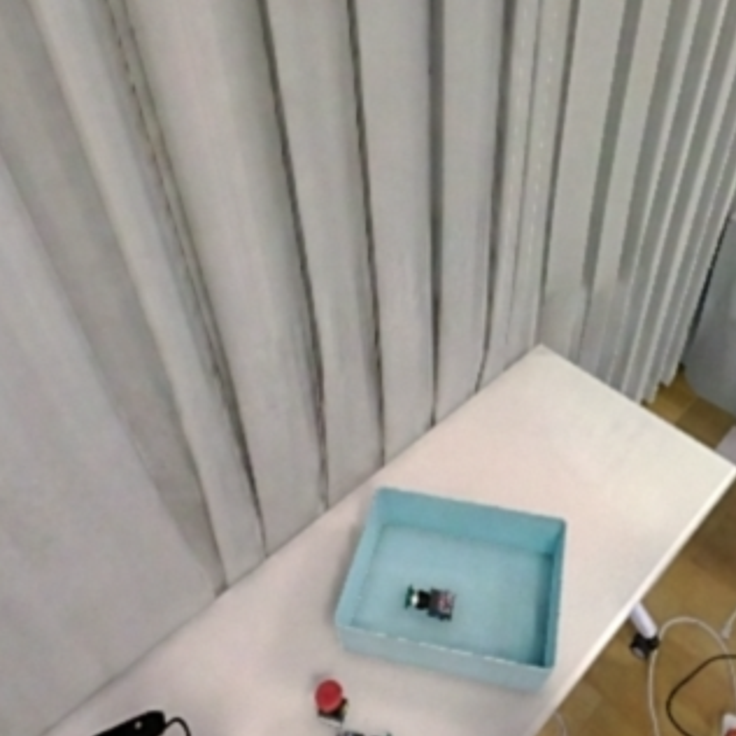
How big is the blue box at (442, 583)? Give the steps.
Actual span ≈ 32.4 cm
Opposite edges: (351, 565), (560, 607)
Span in the image = √((560 - 351)² + (607 - 565)²) = 213 px
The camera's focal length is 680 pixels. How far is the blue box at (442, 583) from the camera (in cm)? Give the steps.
Depth = focal length · actual span / span in the image = 680 · 32.4 / 213 = 103.4 cm
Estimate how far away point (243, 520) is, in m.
1.014
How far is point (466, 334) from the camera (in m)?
1.247
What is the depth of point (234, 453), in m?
0.939
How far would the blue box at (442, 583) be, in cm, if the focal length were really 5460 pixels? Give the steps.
Depth = focal length · actual span / span in the image = 5460 · 32.4 / 213 = 830.5 cm
